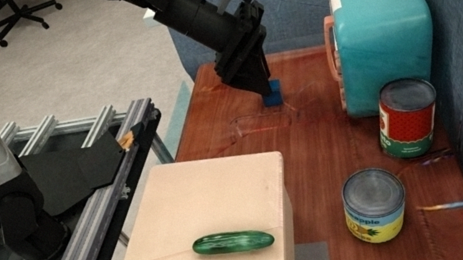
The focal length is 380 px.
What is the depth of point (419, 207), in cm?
43.6
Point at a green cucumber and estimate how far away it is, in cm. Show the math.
Pixel: (261, 238)
Endpoints: (192, 245), (274, 238)
Apparent span = √((274 - 192)² + (245 - 238)²) = 82 px
Real span ≈ 7.4 cm
Distance from the camera = focal length × real span / apparent span = 380 × 7.4 / 82 = 34.3 cm
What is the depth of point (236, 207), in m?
0.370
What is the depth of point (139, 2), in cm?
45.2
